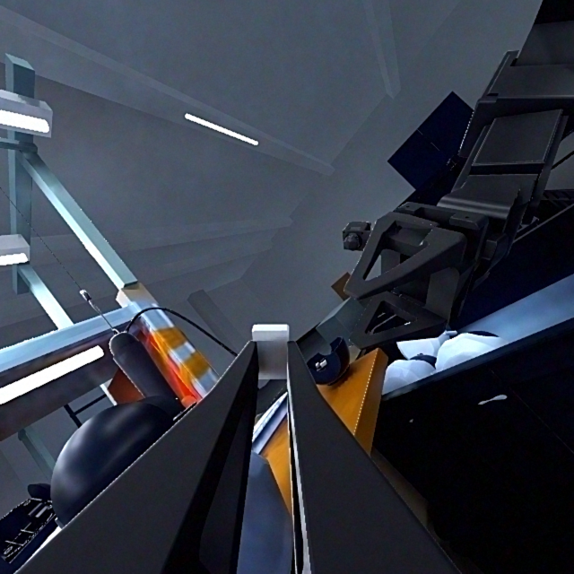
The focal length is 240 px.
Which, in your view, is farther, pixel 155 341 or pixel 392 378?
pixel 155 341

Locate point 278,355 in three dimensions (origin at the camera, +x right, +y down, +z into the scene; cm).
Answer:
(-0.3, 2.8, 9.6)

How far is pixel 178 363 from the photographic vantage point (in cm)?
60.6

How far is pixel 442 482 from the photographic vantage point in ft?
1.607

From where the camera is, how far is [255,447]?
443 mm

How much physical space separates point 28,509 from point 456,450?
781mm

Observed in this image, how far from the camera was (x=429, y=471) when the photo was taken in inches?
19.48

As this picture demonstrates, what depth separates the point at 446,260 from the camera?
15.7 cm

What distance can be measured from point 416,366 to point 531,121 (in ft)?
1.376

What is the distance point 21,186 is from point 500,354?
133.5 centimetres

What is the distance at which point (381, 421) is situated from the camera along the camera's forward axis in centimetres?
49.1

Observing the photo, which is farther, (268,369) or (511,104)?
(511,104)

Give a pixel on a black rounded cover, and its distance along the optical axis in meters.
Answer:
[318,367], 0.427 meters

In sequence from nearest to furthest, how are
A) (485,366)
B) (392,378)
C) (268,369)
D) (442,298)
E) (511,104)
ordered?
(268,369)
(442,298)
(511,104)
(485,366)
(392,378)

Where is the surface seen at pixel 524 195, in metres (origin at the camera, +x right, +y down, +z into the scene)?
(0.213, -0.082, 0.212)

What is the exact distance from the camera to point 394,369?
503mm

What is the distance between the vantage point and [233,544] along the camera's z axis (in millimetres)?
63

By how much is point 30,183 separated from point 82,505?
42.99 inches
